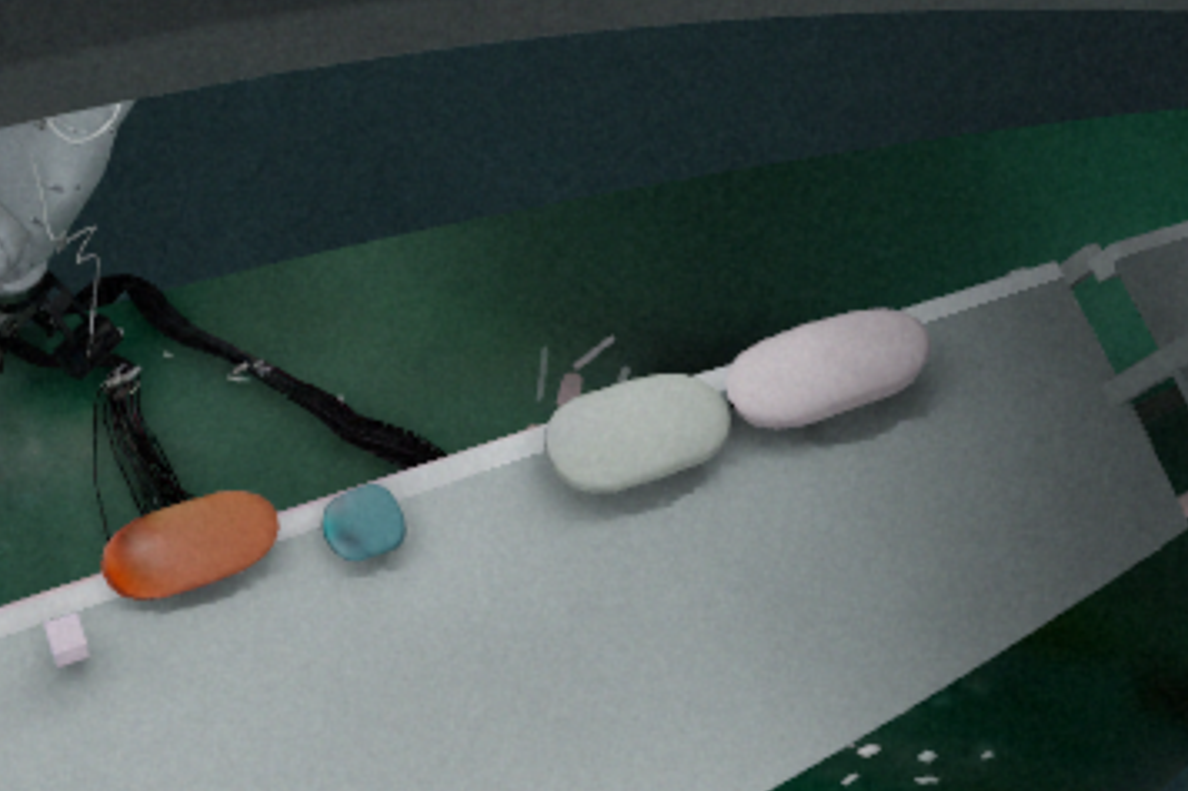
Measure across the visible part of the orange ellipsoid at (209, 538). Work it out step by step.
True span ≈ 12.3 cm
Edges: (103, 574), (276, 516)
Span in the image = √((276 - 103)² + (574 - 516)²) = 182 px
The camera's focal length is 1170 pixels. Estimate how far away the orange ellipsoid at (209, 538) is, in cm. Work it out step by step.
Depth = focal length · true span / span in the image = 1170 · 12.3 / 182 = 79.1 cm
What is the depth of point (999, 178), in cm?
194.1
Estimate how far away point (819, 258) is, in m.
1.698
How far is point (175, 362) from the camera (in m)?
1.291
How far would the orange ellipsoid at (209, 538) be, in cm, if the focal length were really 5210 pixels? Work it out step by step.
Depth = focal length · true span / span in the image = 5210 · 12.3 / 182 = 352.1 cm
